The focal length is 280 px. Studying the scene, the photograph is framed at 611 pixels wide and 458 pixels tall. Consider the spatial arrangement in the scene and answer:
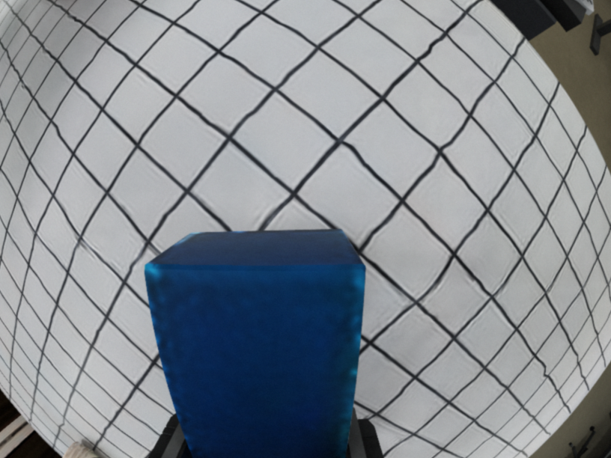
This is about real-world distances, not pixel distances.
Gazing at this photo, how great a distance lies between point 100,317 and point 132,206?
0.09 metres

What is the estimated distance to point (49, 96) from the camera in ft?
0.45

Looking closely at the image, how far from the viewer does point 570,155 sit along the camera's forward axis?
5.67 inches

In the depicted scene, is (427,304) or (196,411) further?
(427,304)

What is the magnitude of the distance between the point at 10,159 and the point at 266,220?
9.91 inches

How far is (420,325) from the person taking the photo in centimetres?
15.5

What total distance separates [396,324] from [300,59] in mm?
167

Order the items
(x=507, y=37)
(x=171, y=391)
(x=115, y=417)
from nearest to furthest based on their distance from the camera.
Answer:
1. (x=171, y=391)
2. (x=507, y=37)
3. (x=115, y=417)

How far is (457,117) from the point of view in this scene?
0.14 meters

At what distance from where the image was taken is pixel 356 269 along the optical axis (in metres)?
0.06

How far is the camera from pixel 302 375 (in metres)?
0.06

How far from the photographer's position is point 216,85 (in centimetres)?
14.0

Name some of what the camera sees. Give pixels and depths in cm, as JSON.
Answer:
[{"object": "dark blue box", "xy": [237, 383], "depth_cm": 6.3}]

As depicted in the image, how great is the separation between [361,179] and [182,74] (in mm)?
126

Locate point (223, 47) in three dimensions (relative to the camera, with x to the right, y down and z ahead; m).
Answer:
(-0.049, -0.111, 0.138)

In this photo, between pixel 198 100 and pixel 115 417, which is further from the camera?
pixel 115 417

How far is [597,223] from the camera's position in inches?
5.86

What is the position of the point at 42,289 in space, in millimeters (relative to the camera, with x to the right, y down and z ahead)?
(-220, 50, 152)
